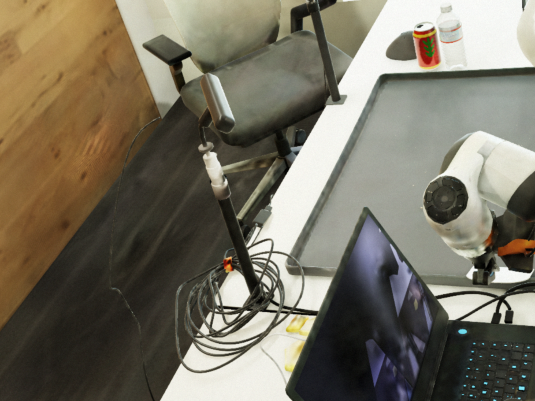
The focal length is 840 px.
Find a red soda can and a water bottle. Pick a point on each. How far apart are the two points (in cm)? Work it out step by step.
Red soda can: pixel (422, 29), depth ≈ 229.6 cm
Water bottle: pixel (453, 60), depth ≈ 228.0 cm
Difference in the image plane ≈ 11.9 cm
Depth difference = 229.6 - 228.0 = 1.6 cm
Distance = sqrt(difference in the image plane^2 + depth difference^2) = sqrt(11.9^2 + 1.6^2) = 12.0 cm
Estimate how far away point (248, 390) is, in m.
1.557
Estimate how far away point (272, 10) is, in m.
3.174
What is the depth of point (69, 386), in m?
2.799
